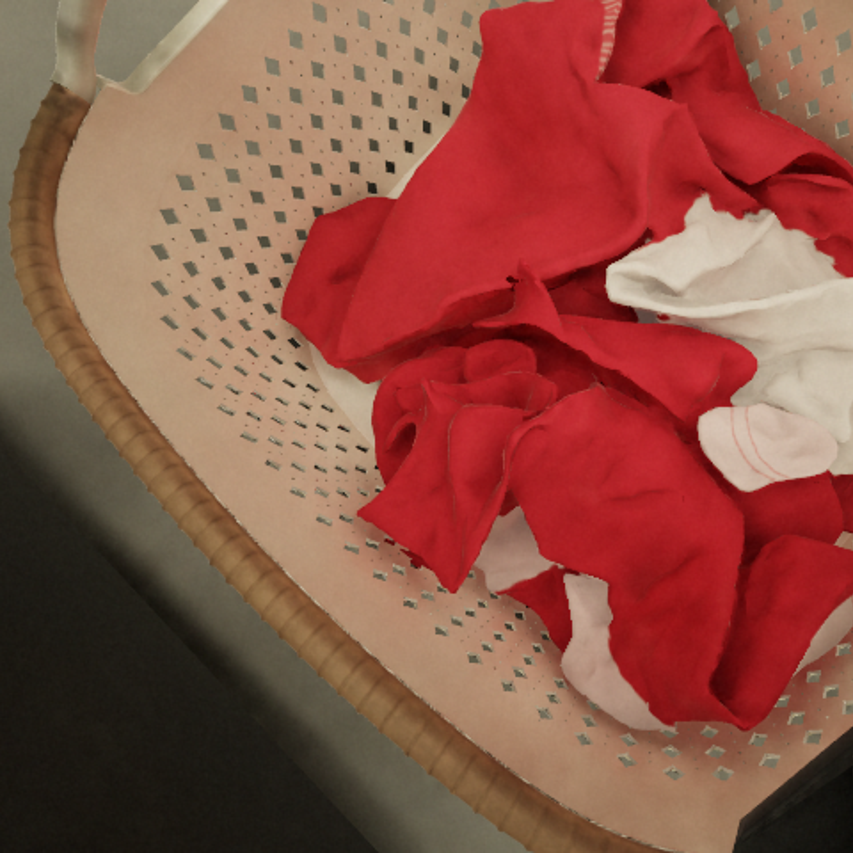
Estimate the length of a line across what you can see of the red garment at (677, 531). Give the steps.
Real size: about 16.8 cm
Endpoints: (433, 344), (829, 648)
Size in the image = sqrt((829 - 433)^2 + (648 - 344)^2) = 499 px
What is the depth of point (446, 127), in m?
0.340
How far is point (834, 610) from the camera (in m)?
0.212
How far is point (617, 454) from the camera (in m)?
0.230
